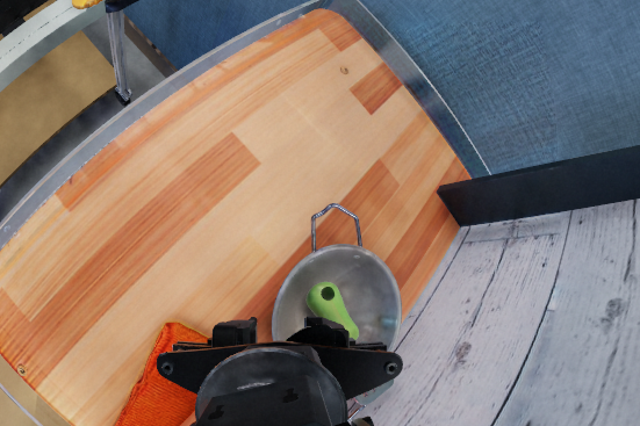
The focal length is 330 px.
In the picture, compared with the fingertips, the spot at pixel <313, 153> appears higher.
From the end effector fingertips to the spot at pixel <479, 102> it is 12.0 inches.
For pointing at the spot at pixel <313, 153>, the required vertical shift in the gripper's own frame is up.
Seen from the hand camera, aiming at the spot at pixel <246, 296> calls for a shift up.
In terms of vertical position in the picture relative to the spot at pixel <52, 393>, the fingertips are further up.
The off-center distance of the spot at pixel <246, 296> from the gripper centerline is 0.9 inches left.
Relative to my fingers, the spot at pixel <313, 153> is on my right.
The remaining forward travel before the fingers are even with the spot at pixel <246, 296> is 0.8 inches.
